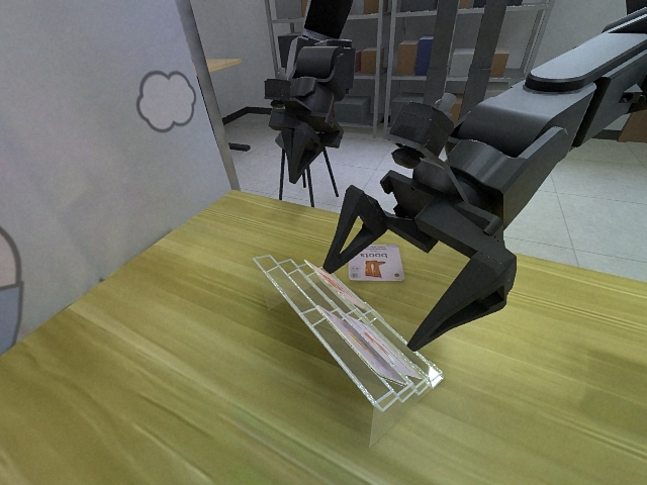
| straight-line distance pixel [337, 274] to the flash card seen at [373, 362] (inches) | 8.5 |
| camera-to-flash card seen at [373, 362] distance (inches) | 8.8 |
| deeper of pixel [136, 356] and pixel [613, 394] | pixel [136, 356] |
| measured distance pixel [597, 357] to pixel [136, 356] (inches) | 20.3 |
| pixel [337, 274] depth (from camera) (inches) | 17.1 |
